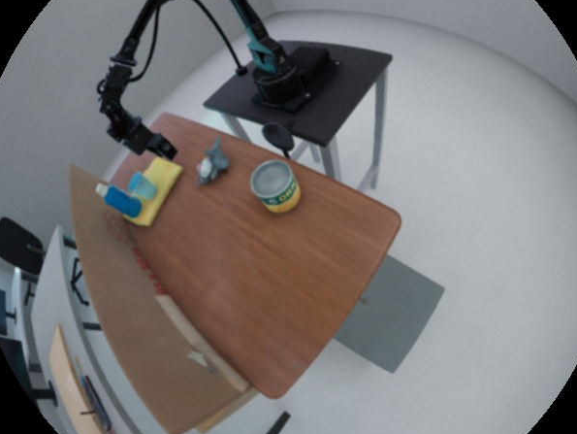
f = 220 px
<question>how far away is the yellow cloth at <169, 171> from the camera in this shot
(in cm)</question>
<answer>48.1</answer>
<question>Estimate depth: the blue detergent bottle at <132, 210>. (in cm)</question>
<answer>43.5</answer>
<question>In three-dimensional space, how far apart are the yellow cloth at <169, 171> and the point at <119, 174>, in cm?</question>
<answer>29.9</answer>
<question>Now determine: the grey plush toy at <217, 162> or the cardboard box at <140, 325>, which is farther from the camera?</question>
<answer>grey plush toy</answer>
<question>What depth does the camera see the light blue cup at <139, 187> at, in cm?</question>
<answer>41.4</answer>
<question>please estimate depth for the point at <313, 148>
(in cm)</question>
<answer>114.6</answer>
